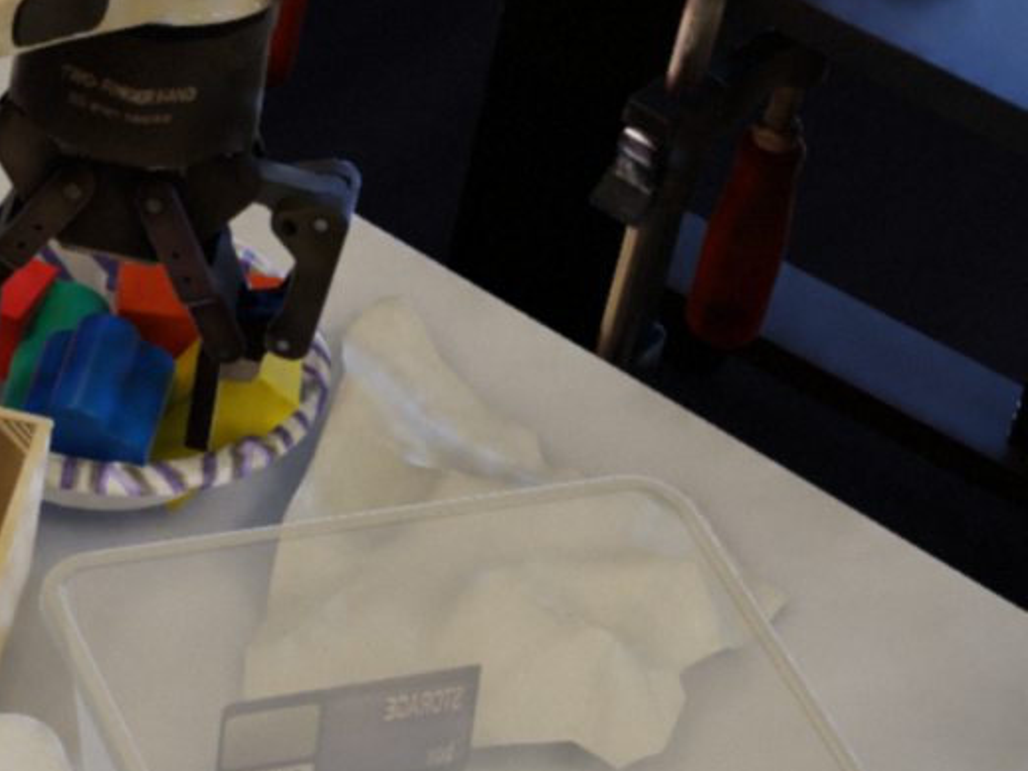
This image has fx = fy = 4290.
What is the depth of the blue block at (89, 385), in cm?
139.8
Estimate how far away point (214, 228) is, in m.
1.29
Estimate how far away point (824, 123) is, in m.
2.91
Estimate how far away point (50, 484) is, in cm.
134.9
